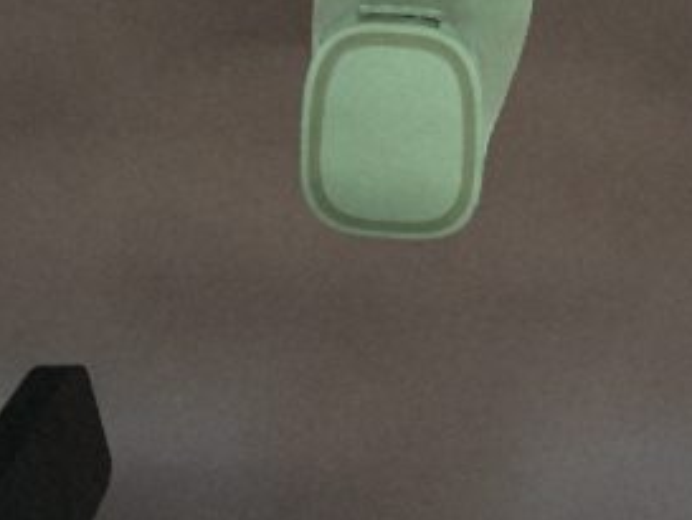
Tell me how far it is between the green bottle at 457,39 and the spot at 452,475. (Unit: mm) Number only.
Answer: 434
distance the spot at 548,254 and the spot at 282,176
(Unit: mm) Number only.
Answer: 148
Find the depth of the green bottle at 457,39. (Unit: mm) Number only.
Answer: 173
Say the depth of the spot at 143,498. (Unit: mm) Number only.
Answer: 613
